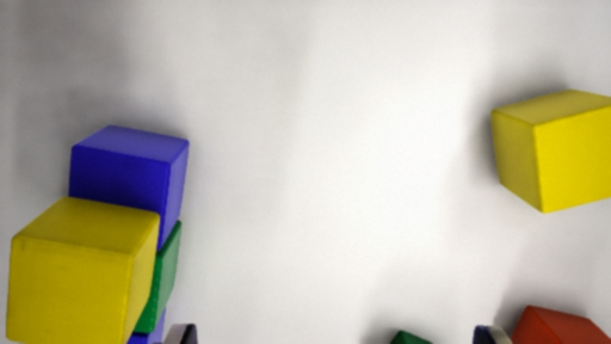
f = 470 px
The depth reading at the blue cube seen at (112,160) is 9 inches.
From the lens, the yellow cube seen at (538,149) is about 9 inches away.
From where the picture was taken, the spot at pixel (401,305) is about 12 inches away.
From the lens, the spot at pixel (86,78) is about 10 inches away.
